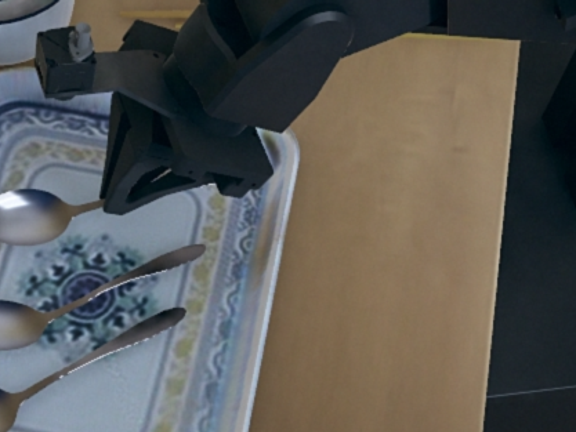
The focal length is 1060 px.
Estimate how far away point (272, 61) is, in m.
0.524
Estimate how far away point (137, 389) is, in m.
0.616
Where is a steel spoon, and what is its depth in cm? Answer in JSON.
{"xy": [8, 224], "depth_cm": 64.7}
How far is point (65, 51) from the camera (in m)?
0.521
